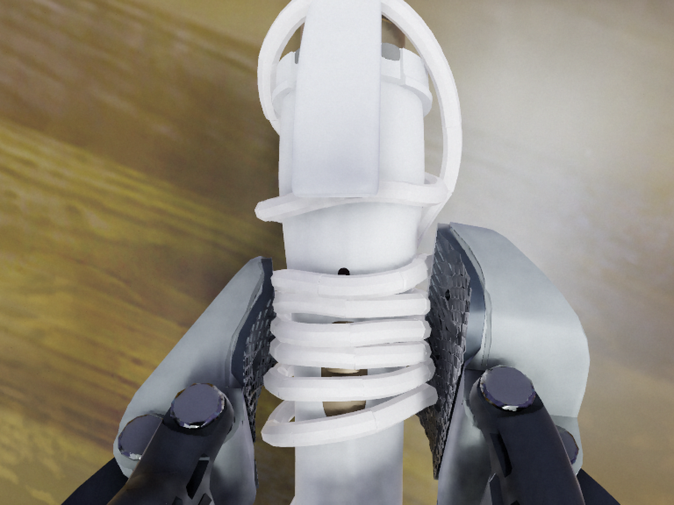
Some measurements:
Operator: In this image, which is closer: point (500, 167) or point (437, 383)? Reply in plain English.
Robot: Weighing point (500, 167) against point (437, 383) for camera distance, the nearer is point (437, 383).
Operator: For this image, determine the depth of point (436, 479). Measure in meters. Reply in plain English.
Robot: The estimated depth of point (436, 479) from the camera is 0.115 meters.
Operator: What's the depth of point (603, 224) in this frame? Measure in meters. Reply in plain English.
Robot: The distance between the camera and point (603, 224) comes out to 0.238 meters.
